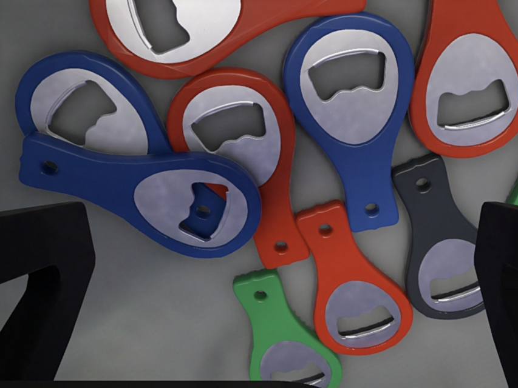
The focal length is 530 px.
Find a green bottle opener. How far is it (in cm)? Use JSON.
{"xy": [291, 339], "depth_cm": 26.6}
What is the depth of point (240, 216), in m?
0.220
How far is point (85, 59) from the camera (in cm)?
18.9
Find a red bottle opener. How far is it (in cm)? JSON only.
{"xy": [266, 157], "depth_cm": 21.4}
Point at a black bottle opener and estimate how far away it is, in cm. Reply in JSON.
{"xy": [444, 234], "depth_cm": 23.8}
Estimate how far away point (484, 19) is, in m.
0.190
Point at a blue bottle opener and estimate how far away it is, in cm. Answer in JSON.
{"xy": [81, 171], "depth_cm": 20.5}
